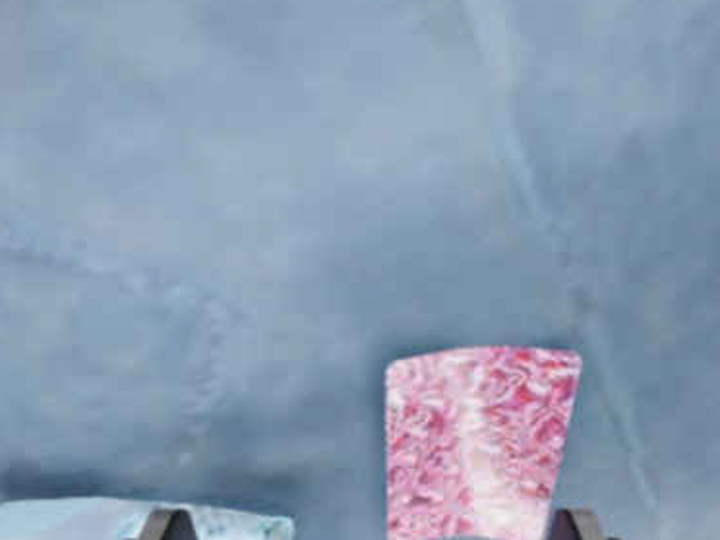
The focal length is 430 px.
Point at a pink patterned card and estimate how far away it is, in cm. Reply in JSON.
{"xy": [463, 405], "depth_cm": 13.3}
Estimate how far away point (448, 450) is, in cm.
14.1
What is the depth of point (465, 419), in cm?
13.6
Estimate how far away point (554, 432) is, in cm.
13.4
